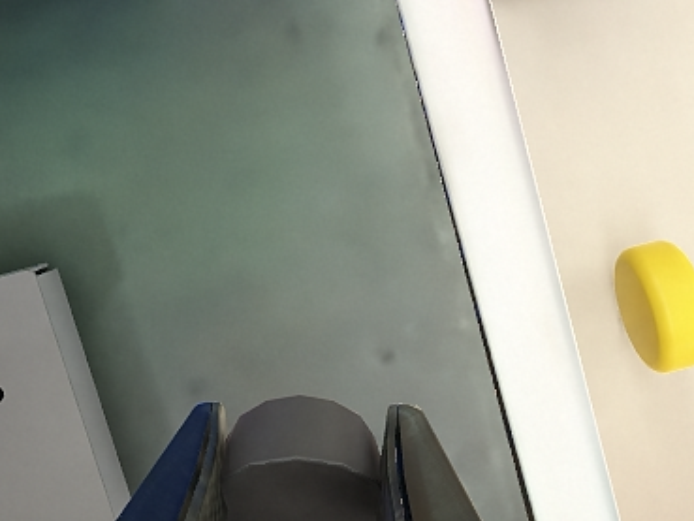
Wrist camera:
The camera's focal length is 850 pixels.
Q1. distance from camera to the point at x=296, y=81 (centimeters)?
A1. 21.0

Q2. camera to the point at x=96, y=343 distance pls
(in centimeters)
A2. 21.7

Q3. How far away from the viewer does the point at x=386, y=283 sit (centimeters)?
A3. 21.6

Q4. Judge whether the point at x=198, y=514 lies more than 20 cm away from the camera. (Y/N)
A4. N.

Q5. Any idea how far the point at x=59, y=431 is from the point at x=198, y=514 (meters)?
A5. 0.134

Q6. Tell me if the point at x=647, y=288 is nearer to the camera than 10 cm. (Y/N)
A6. N.

